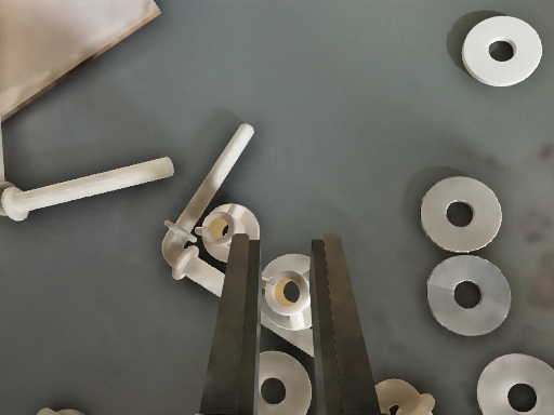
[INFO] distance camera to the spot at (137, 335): 0.180 m.
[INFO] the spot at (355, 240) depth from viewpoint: 0.172 m.
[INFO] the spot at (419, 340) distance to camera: 0.162 m.
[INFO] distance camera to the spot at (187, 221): 0.174 m.
